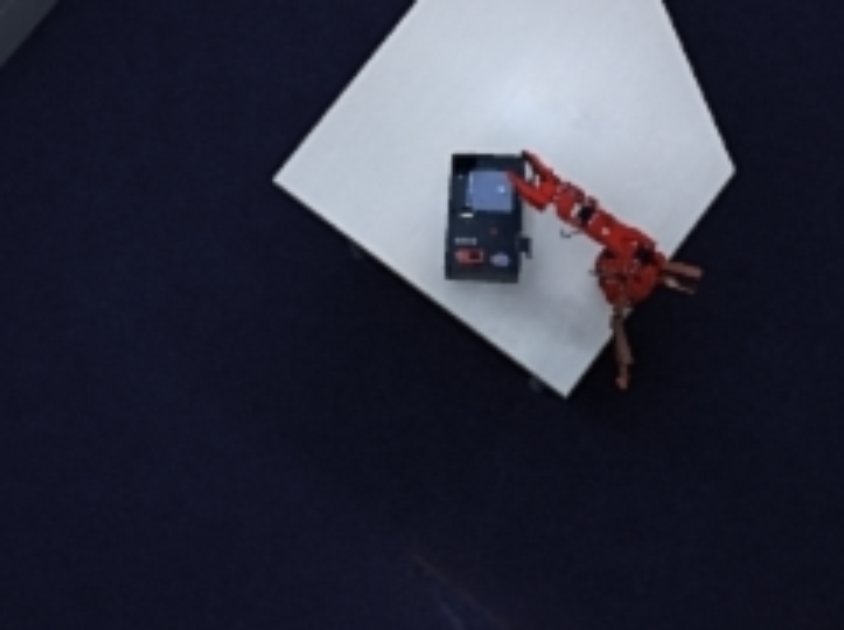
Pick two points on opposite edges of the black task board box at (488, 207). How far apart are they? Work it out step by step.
Real size: about 27.3 cm
Opposite edges: (488, 154), (488, 283)
Size in the image = 283 - 154 = 129 px
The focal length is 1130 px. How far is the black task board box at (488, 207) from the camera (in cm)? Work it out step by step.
Depth = focal length * real size / size in the image = 1130 * 27.3 / 129 = 239.1 cm
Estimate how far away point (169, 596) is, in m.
2.999
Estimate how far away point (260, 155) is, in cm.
327.8
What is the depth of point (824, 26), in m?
3.206
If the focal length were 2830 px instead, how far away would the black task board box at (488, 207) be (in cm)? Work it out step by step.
Depth = focal length * real size / size in the image = 2830 * 27.3 / 129 = 598.9 cm
